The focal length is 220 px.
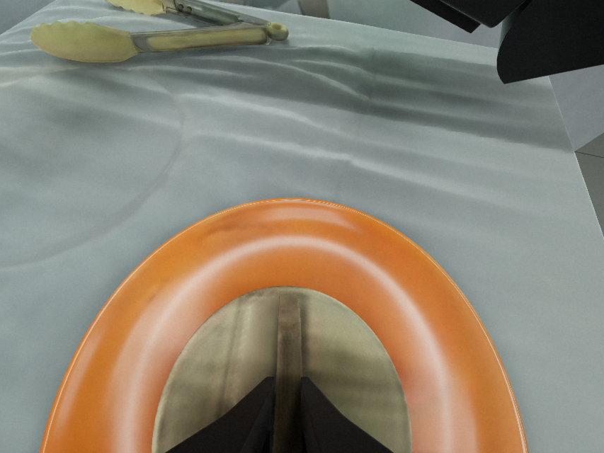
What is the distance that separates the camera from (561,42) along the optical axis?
0.131 m

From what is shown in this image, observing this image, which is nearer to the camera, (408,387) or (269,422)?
(269,422)

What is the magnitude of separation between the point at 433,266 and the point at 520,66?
0.143m

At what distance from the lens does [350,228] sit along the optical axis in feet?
0.464

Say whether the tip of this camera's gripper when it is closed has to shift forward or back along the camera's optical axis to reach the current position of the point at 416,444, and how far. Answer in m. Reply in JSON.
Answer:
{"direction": "forward", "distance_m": 0.026}

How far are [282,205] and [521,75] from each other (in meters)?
0.181

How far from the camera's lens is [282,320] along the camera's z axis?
0.088 m

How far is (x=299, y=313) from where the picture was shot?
0.093 metres

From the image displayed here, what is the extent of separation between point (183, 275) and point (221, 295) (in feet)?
0.084

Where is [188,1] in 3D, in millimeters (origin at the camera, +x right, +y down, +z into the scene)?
(-128, -255, 246)

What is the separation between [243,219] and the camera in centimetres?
13.9

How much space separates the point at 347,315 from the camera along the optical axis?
0.330 ft

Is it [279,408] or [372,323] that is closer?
[279,408]

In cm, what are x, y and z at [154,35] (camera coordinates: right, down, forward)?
(-14.8, -19.2, 21.7)

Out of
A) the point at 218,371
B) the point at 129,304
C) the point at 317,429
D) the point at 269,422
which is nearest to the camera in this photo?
the point at 317,429

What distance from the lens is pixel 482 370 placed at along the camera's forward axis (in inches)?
4.30

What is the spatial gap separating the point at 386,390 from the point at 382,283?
0.186 feet

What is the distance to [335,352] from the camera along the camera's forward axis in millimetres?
94

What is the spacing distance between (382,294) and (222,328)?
3.51 inches

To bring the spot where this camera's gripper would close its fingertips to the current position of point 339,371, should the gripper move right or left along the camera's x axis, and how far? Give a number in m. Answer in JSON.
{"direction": "right", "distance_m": 0.020}

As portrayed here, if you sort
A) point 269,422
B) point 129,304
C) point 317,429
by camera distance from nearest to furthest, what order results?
point 317,429 < point 269,422 < point 129,304

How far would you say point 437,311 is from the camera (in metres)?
0.124

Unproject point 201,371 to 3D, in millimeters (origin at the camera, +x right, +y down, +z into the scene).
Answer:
(-41, 59, 89)

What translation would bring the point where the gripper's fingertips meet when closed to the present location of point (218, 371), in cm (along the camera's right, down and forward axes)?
(-2.9, 0.0, 1.1)

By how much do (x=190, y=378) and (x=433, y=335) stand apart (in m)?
0.120

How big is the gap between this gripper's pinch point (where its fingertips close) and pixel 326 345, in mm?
25

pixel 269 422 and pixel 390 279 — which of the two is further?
pixel 390 279
